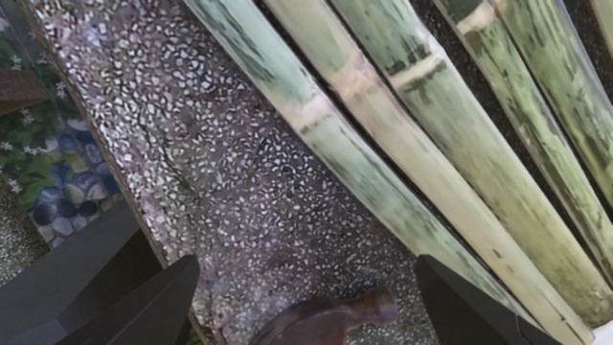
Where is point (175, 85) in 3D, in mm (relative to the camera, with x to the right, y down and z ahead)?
(-77, -51, 169)

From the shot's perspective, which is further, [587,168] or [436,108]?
[587,168]

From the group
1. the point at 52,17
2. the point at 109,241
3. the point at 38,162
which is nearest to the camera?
the point at 52,17

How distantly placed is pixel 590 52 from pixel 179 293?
0.325 meters

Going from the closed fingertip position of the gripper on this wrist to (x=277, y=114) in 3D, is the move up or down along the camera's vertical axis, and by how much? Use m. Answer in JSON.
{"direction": "up", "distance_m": 0.072}

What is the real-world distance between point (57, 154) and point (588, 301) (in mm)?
942

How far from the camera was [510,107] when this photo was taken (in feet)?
0.611

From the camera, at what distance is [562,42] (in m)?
0.179

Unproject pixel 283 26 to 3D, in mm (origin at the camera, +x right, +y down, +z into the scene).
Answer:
(-12, -77, 151)

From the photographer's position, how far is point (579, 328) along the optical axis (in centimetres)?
23.9

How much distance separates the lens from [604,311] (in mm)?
237

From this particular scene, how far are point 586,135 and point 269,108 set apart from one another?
221 millimetres

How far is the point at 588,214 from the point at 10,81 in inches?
35.55

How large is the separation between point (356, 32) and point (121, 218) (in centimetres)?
40.9

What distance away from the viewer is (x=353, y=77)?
0.162 m

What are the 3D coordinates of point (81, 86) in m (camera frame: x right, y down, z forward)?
(-0.125, -0.048, 0.160)

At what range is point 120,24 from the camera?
0.517 feet

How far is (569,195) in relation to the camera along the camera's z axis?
0.209m

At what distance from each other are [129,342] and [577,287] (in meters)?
0.304

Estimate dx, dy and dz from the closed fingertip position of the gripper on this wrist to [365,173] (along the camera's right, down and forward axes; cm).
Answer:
(3.6, -3.4, 6.3)

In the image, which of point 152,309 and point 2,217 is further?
point 2,217

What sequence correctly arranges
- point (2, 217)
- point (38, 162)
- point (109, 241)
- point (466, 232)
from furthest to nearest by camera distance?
1. point (38, 162)
2. point (2, 217)
3. point (109, 241)
4. point (466, 232)

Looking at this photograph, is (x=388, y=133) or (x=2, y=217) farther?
(x=2, y=217)

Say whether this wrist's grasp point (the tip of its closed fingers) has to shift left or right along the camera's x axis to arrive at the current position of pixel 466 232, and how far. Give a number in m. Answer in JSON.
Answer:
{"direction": "right", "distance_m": 0.110}

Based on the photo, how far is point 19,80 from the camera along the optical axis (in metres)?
0.590

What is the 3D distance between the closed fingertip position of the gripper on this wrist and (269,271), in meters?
0.103

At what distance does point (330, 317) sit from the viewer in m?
0.198
